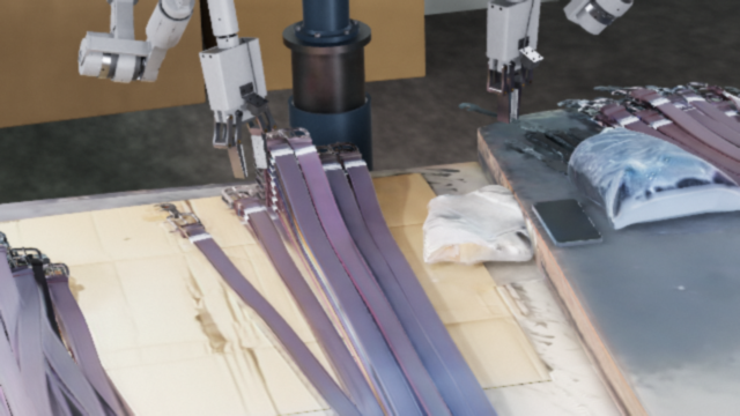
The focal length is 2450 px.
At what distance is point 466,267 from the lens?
12.755ft

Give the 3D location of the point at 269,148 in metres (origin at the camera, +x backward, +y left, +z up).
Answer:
(-4.084, 0.167, 0.099)

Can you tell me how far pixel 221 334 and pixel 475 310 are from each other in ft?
1.284

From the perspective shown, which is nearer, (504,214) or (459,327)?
(459,327)

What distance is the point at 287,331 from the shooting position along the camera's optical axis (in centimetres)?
368.7

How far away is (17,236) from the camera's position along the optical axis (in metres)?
4.045

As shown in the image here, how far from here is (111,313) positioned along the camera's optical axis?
148.46 inches

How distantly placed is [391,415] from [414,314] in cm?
30.5

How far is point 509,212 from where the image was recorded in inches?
156.42

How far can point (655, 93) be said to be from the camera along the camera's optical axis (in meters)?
4.246

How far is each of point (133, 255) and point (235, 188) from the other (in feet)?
0.872

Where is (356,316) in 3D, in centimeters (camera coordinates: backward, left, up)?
(-364.6, 2.0, -16.1)

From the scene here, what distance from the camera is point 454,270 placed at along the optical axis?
12.720ft

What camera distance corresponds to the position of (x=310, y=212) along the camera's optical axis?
3.959 metres

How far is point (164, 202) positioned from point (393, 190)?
39.0 centimetres

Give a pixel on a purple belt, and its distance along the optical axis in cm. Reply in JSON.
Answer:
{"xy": [331, 227], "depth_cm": 392.5}

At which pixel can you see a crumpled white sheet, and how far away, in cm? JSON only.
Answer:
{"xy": [501, 221], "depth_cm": 395.1}

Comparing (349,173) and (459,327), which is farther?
(349,173)
